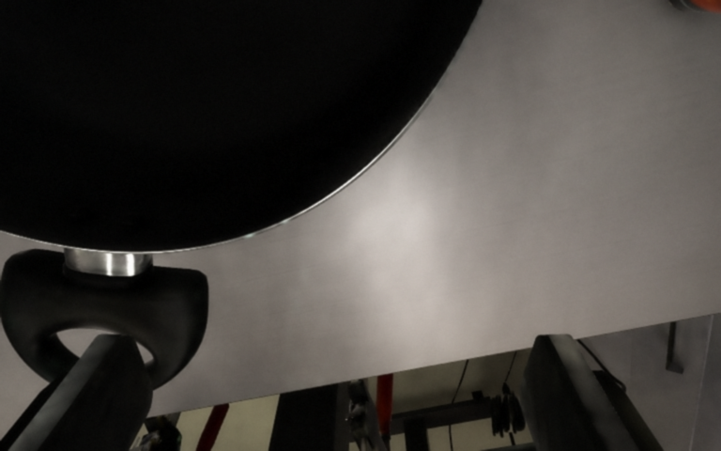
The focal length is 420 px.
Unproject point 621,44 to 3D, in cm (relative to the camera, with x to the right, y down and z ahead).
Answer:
(13.1, -9.1, 21.3)

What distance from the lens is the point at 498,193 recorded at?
25.3 centimetres

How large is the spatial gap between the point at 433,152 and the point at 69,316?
0.189 m

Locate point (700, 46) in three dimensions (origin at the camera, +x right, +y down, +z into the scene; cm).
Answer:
(17.1, -9.0, 21.3)

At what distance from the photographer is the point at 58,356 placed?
0.578ft

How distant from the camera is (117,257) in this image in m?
0.161

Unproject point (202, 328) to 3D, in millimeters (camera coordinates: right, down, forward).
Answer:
(-65, 42, 174)

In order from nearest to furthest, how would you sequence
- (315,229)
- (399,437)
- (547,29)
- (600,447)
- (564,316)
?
1. (600,447)
2. (547,29)
3. (315,229)
4. (564,316)
5. (399,437)

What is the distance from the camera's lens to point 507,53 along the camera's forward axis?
216 mm

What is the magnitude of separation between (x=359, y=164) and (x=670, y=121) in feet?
0.643

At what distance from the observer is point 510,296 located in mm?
290

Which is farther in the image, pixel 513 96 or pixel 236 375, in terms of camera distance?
pixel 236 375

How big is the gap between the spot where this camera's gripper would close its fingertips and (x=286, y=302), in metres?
0.197

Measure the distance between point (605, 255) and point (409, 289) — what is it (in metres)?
0.128

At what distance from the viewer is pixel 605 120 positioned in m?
0.232

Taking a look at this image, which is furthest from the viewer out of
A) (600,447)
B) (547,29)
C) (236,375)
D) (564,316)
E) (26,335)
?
(236,375)

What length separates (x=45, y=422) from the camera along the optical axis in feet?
0.230

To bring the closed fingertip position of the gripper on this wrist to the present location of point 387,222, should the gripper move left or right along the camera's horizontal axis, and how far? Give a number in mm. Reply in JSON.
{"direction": "right", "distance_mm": 22}

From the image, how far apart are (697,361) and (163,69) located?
31.63 inches

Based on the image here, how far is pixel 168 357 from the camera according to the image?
0.171 m

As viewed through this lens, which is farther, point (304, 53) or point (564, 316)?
point (564, 316)

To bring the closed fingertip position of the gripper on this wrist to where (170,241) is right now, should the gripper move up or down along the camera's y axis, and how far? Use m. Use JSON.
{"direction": "up", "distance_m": 0.018}

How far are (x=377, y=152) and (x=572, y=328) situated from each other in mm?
244

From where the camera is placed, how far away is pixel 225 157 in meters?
0.220

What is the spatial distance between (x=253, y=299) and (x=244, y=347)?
47 mm

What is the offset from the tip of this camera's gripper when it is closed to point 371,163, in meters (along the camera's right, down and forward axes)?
(0.009, -0.044, 0.026)

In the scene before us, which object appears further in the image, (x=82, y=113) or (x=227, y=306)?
(x=227, y=306)
